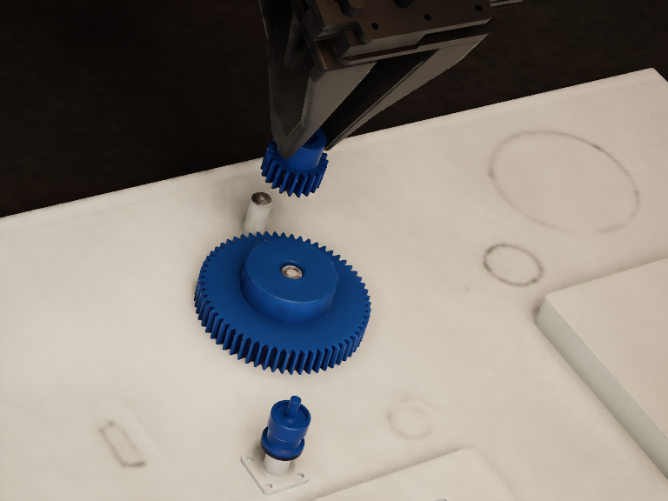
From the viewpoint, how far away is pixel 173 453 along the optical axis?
681 millimetres

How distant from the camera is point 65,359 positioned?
0.701 metres

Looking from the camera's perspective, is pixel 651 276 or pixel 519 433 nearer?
pixel 519 433

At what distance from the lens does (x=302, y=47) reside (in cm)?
68.8

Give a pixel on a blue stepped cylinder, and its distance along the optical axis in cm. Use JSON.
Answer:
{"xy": [281, 429], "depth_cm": 66.5}

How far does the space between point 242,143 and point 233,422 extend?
0.513ft

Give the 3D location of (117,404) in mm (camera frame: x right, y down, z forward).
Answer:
(-72, 51, 692)

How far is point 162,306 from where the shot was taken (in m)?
0.731

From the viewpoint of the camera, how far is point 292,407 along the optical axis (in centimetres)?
66.4

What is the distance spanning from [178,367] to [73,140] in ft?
0.417

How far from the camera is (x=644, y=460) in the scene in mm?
730

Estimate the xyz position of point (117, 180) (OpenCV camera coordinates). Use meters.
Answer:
(-0.081, -0.026, 0.785)

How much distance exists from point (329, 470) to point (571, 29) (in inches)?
12.37

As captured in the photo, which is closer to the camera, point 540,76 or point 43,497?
point 43,497

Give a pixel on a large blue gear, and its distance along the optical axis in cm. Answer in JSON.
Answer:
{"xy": [228, 281], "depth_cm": 73.3}

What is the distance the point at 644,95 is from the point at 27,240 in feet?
0.966

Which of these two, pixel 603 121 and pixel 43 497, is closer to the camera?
pixel 43 497

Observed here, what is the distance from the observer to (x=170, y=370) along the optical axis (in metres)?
0.709

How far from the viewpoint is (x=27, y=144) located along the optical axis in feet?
2.586
